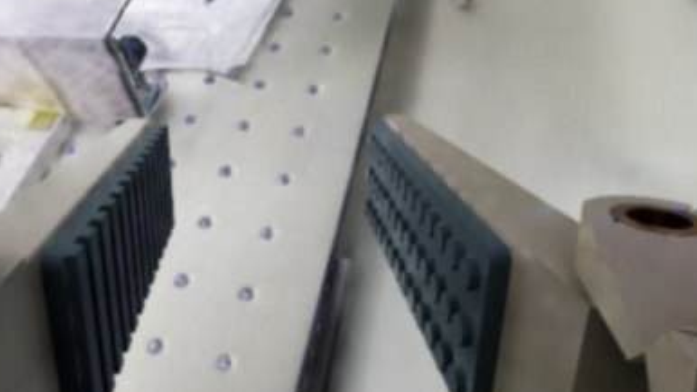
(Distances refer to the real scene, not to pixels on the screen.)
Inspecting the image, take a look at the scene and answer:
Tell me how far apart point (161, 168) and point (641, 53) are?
0.815ft

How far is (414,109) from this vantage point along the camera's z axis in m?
0.260

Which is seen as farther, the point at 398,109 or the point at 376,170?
the point at 398,109

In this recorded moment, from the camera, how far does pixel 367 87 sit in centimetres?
25.2

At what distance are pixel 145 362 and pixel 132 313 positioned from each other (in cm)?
13.0

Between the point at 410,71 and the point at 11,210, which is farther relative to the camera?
the point at 410,71

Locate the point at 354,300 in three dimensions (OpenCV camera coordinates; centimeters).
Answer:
(0.1, 3.8, 20.8)

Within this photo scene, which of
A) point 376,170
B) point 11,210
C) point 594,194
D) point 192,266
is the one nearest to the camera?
point 11,210

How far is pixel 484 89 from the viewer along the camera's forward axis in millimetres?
265

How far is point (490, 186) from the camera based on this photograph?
0.066 m

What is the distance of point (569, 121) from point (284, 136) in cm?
11.8

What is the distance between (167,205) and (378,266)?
0.131 meters

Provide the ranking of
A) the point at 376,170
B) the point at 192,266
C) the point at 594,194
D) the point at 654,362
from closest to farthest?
1. the point at 654,362
2. the point at 376,170
3. the point at 192,266
4. the point at 594,194

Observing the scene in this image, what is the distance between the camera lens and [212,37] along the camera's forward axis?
273mm

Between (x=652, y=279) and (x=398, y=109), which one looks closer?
(x=652, y=279)

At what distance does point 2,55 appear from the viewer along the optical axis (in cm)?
21.6

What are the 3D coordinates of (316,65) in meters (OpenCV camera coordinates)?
(-0.015, -0.060, 0.262)

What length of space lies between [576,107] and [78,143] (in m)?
0.217

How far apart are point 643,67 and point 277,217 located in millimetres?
173

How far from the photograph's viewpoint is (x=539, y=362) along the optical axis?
48mm

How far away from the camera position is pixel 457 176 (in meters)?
0.070

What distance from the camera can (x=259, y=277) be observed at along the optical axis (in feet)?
0.658

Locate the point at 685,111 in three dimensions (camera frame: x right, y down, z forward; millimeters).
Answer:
(133, -34, 252)
